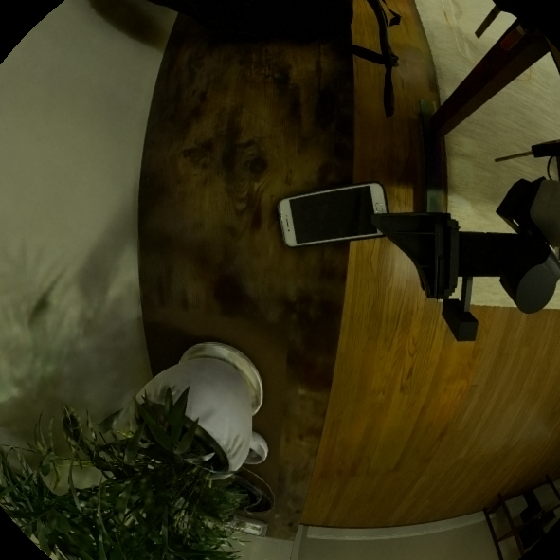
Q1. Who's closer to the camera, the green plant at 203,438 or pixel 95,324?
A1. The green plant at 203,438

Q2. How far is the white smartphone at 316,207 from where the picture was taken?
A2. Roughly 11.9 in

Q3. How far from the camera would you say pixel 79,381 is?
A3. Roughly 10.8 in

